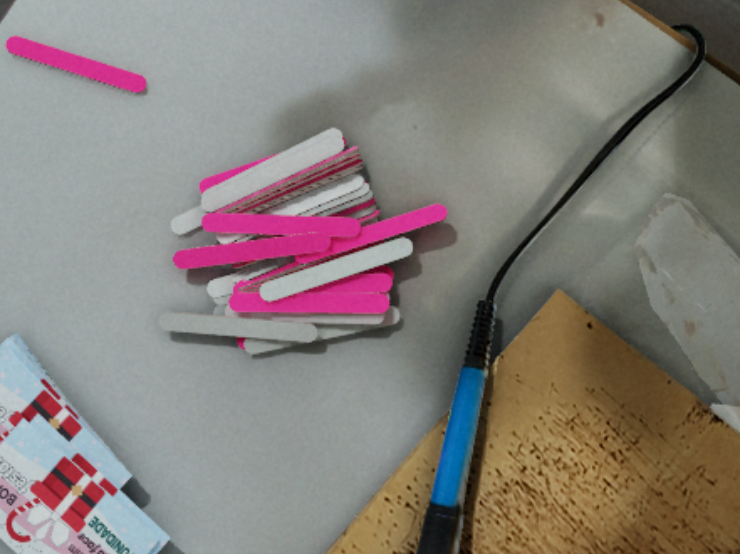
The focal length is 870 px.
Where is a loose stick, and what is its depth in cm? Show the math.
Pixel: (321, 148)
Opposite edges: (201, 206), (343, 141)
Size in pixels = √((343 − 201)² + (206 − 141)²) = 156 px
Actual size ≈ 8.1 cm
Distance = focal length × actual size / size in pixels = 870 × 8.1 / 156 = 45.2 cm
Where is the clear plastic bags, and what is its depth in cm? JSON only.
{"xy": [667, 281], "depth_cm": 42.9}
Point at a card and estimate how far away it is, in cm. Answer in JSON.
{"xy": [37, 526], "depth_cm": 41.8}
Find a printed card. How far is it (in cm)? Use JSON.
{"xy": [0, 398], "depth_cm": 43.1}
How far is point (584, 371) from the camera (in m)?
0.43
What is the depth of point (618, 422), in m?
0.43
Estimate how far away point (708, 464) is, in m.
0.43
